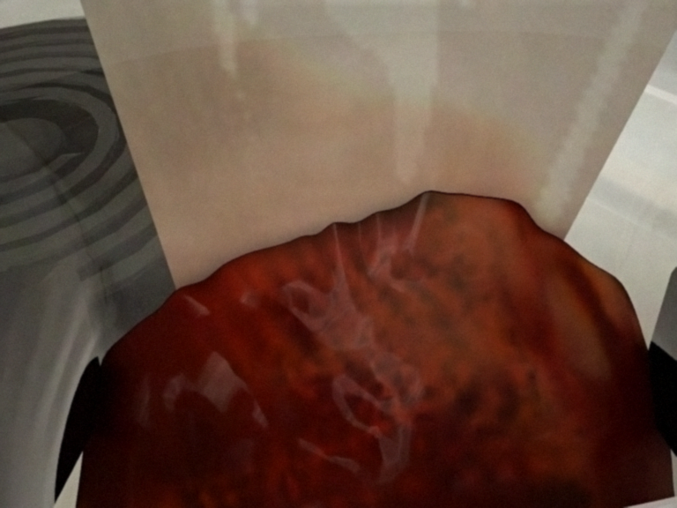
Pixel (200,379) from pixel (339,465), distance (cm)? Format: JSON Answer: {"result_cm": 2.0}
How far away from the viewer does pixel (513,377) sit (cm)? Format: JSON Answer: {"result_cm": 6.4}
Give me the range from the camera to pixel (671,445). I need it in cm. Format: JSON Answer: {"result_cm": 6.4}
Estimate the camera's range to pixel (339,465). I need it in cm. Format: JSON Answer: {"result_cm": 6.3}
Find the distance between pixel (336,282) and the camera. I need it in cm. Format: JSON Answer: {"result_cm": 7.0}
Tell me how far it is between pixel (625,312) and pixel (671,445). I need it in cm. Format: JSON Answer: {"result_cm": 1.6}
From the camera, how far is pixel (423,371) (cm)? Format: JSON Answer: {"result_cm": 6.4}
